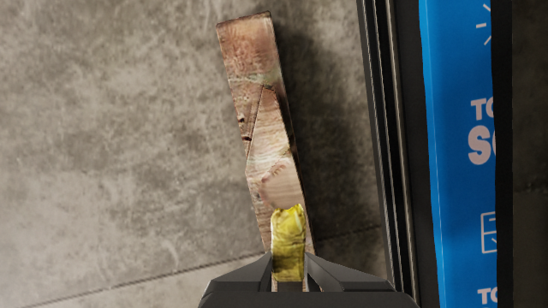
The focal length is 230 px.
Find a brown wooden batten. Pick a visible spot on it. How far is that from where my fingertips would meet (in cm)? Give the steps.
Where the fingertips would meet: at (287, 261), depth ~ 15.4 cm
Brown wooden batten: at (253, 35), depth ~ 16.6 cm
Forward = object depth - fingertip depth = 16.6 - 15.4 = 1.2 cm
Right of the fingertips ~ -2.4 cm
Down from the fingertips ~ -15.7 cm
Straight-line distance = sqrt(forward**2 + right**2 + down**2) = sqrt(1.2**2 + (-2.4)**2 + (-15.7)**2) = 15.9 cm
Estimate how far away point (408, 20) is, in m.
0.128
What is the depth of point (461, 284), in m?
0.139
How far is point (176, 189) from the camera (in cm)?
20.3
